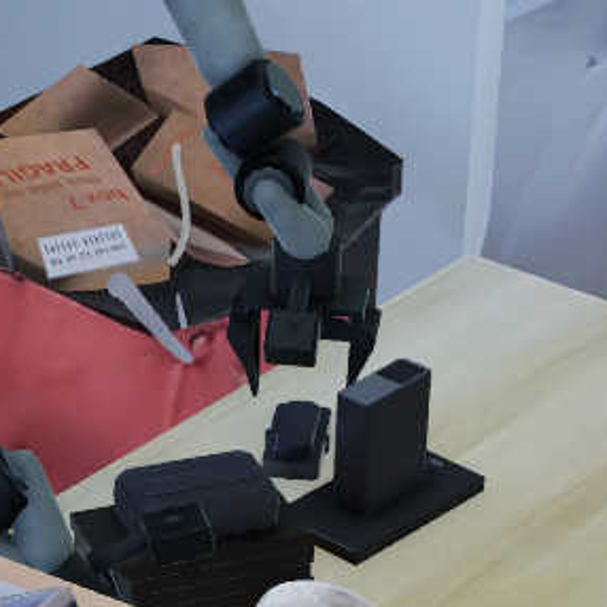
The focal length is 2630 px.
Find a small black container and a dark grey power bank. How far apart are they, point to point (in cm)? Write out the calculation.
Small black container: pixel (298, 440), depth ≈ 220.1 cm
Dark grey power bank: pixel (383, 421), depth ≈ 209.0 cm
Gap in the image plane ≈ 6.7 cm
Depth gap = 220.1 - 209.0 = 11.1 cm
Total distance = √(gap in the image plane² + depth gap²) = √(6.7² + 11.1²) = 13.0 cm
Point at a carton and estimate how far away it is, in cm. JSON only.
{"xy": [47, 204], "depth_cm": 280.2}
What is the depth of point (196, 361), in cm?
278.5
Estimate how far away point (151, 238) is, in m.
2.810
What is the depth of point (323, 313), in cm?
213.9
